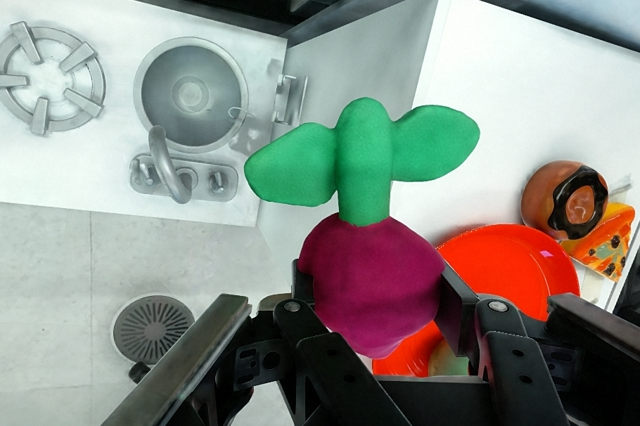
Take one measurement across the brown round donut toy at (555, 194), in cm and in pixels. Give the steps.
True size: about 5.9 cm
Opposite edges: (528, 181), (602, 217)
Apparent size = sqrt((602 - 528)^2 + (217 - 181)^2) = 82 px
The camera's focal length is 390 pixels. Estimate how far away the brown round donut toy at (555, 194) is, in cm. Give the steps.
Distance from the camera = focal length * true size / apparent size = 390 * 5.9 / 82 = 28.1 cm
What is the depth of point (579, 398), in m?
0.112
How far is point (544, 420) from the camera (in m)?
0.072
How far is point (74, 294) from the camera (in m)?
1.044
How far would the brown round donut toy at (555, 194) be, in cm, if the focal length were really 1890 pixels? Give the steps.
Distance from the camera = focal length * true size / apparent size = 1890 * 5.9 / 82 = 136.0 cm
